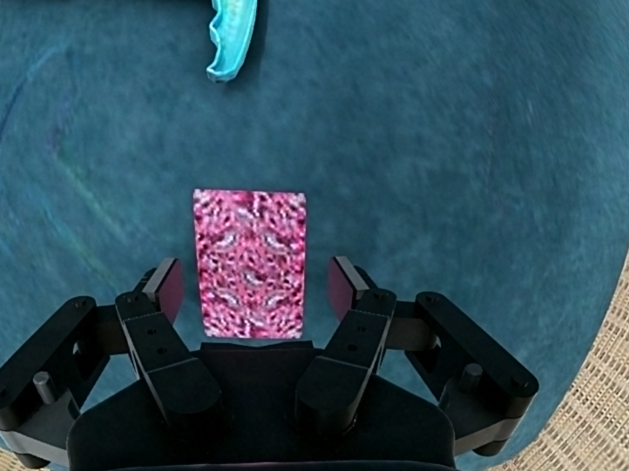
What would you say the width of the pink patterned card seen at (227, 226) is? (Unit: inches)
2.2
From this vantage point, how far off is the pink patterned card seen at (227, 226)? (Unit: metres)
0.163
